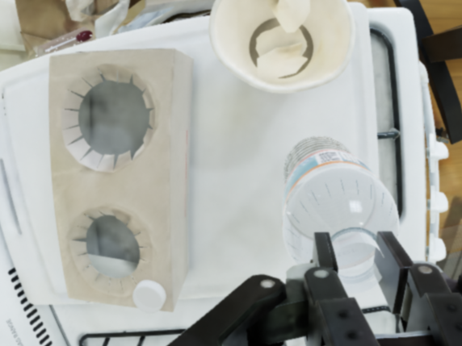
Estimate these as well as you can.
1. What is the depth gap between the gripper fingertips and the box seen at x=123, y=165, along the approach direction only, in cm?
11.1 centimetres ahead.
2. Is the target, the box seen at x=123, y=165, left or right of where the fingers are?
Left, no doubt.
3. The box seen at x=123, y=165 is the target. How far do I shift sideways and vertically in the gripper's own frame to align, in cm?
You'd move 15.5 centimetres left and 1.9 centimetres up.
